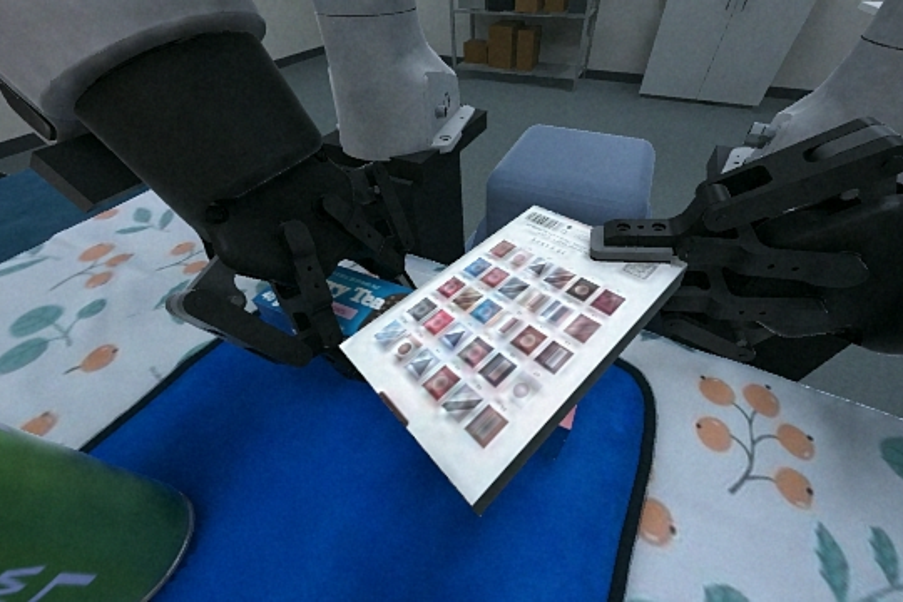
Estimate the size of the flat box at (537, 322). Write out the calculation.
Real size ≈ 12.3 cm
Endpoints: (408, 431), (610, 262)
Apparent size = sqrt((610 - 408)^2 + (431 - 262)^2) = 263 px
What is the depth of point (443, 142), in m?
0.44
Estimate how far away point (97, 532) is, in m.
0.12
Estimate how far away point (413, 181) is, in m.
0.43
